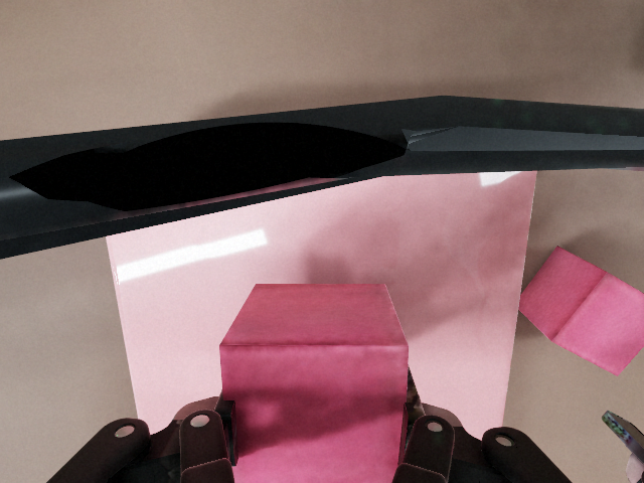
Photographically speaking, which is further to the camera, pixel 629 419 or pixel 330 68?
pixel 629 419

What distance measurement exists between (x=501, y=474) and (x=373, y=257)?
12.0cm

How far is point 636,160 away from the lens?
0.77 inches

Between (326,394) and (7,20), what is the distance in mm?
329

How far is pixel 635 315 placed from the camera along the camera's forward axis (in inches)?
10.46

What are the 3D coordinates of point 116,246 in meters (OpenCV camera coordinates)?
(-0.107, 0.002, 0.211)

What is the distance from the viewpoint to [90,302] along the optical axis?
1.100 feet

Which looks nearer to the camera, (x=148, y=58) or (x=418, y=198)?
(x=418, y=198)

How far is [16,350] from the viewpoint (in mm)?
349

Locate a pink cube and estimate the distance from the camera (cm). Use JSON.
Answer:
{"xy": [602, 324], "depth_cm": 26.8}

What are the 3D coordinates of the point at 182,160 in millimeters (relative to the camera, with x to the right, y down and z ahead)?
(-7, -4, 19)

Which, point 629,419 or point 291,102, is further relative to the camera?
point 629,419

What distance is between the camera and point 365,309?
153 millimetres

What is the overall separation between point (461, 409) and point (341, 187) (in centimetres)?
15.3

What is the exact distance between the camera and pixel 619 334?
27.0 centimetres

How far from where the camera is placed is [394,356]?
0.411ft

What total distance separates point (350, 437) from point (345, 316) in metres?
0.04

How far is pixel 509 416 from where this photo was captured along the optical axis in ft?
1.19
